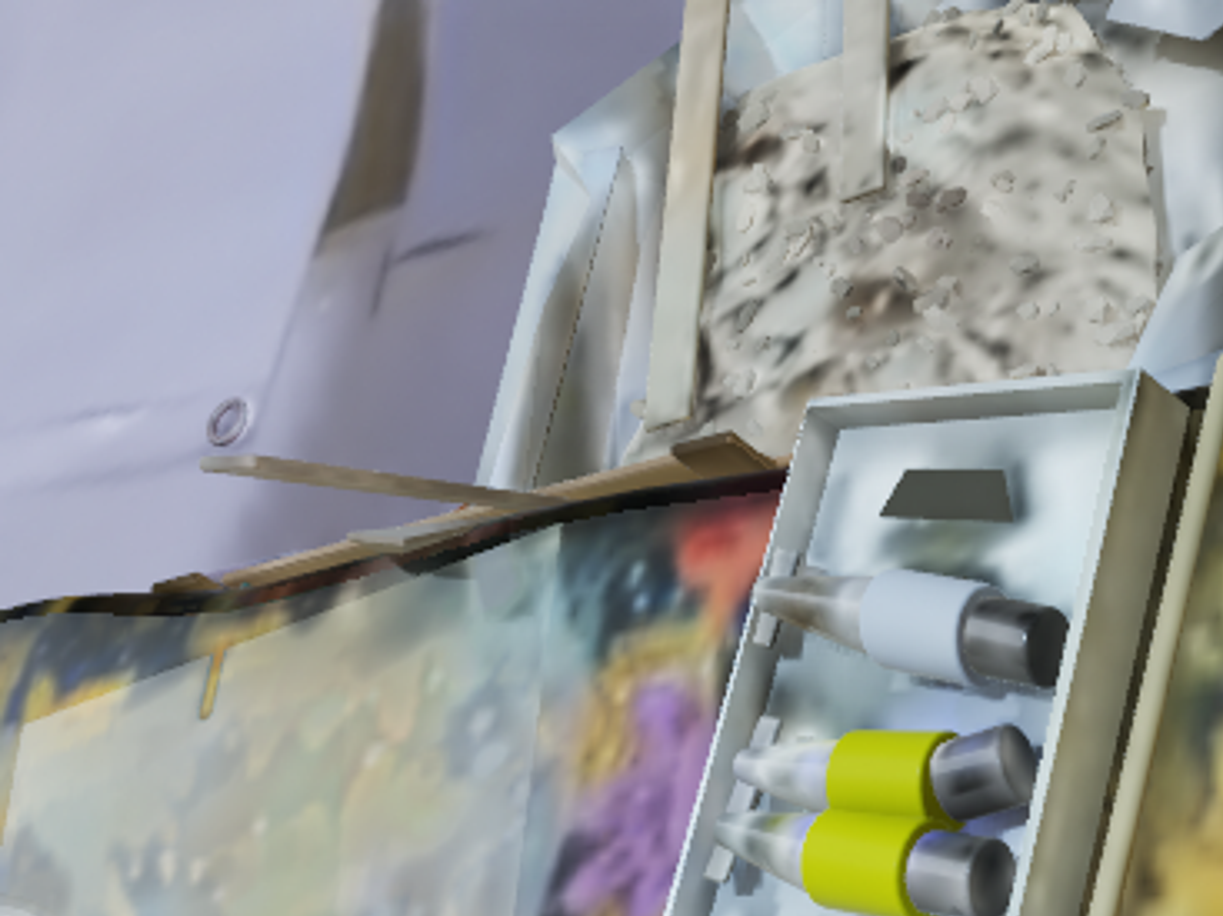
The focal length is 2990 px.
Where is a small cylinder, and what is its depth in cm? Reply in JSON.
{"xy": [928, 861], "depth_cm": 30.6}
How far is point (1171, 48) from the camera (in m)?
0.520
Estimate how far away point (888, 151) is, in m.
0.524
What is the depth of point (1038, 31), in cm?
52.6
